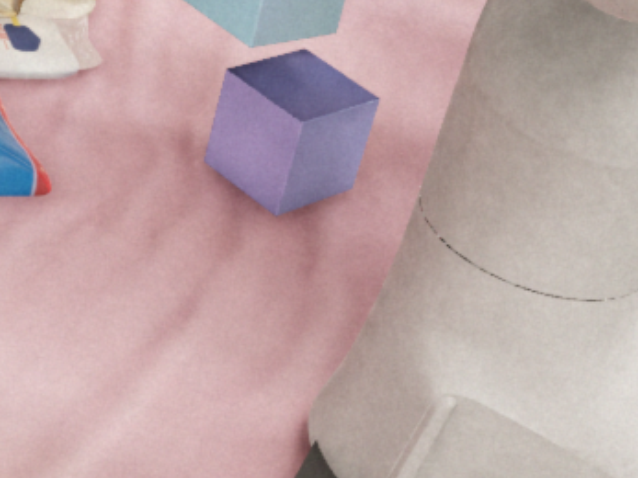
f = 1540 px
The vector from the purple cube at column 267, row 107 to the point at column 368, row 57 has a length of 24.9 centimetres.
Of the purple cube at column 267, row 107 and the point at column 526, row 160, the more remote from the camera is the purple cube at column 267, row 107.
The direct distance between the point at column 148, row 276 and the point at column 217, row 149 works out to 13.1 centimetres.
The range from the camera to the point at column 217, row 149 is 95.6 centimetres.
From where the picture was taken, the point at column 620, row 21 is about 63.3 centimetres away.
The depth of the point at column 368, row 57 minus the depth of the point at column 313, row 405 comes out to 37.7 centimetres.
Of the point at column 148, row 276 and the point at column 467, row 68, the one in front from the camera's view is the point at column 467, row 68.
